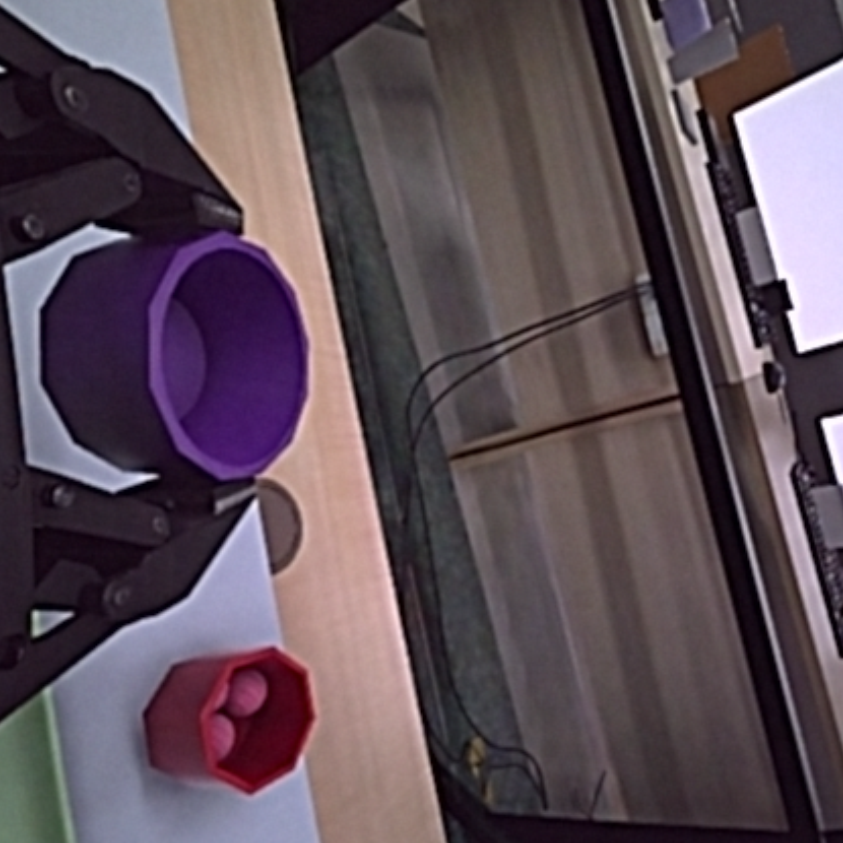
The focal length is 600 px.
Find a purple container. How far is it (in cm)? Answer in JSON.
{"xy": [175, 370], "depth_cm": 16.1}
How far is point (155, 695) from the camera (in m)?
0.23
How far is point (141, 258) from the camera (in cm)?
12.7
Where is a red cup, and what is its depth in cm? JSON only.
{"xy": [254, 750], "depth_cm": 24.3}
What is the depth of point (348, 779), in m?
0.32
